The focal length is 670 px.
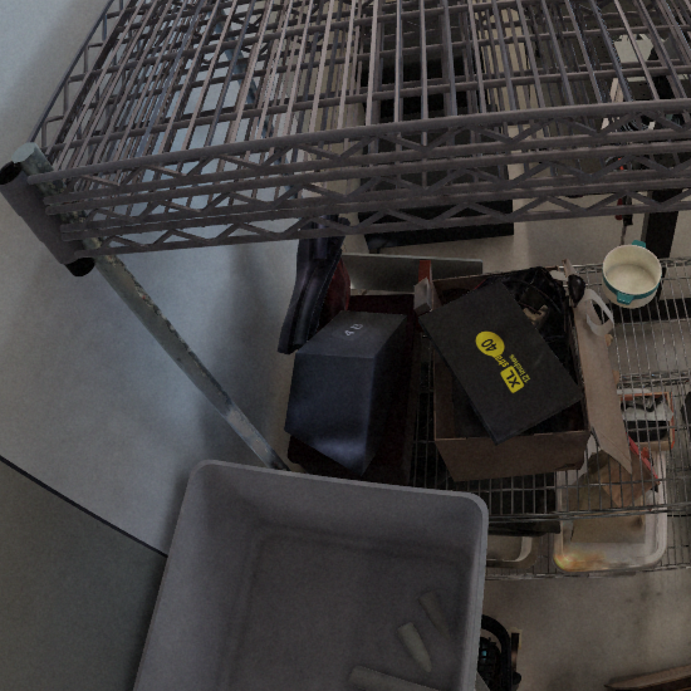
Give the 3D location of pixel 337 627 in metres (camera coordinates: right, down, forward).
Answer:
(-0.006, 0.452, 1.017)

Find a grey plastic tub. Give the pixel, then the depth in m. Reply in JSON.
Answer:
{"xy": [228, 657], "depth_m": 0.997}

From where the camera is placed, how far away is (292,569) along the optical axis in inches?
42.71

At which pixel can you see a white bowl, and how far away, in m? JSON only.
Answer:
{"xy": [631, 282], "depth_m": 1.334}

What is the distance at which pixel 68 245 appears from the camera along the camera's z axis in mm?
575

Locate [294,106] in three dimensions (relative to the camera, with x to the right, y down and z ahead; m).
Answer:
(-0.036, -0.175, 0.471)

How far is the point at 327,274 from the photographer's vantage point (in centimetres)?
114.4

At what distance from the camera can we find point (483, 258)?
7.635ft

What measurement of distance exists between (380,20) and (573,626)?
1.652 m

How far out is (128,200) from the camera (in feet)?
1.666

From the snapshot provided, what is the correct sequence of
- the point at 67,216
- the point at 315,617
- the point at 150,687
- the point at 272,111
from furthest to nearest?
the point at 315,617 → the point at 150,687 → the point at 67,216 → the point at 272,111

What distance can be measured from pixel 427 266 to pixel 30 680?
0.907m

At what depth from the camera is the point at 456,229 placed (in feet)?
7.626

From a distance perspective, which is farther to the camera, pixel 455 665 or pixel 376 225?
pixel 455 665

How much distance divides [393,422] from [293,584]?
320 millimetres

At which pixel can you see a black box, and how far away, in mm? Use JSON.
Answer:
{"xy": [503, 391], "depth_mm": 1015}

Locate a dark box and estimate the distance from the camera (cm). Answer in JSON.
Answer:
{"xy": [351, 353], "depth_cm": 101.8}

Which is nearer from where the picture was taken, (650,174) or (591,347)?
(650,174)

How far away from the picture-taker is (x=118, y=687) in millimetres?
783

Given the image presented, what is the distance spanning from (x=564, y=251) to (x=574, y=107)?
196.9 cm

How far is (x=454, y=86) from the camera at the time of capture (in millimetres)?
441
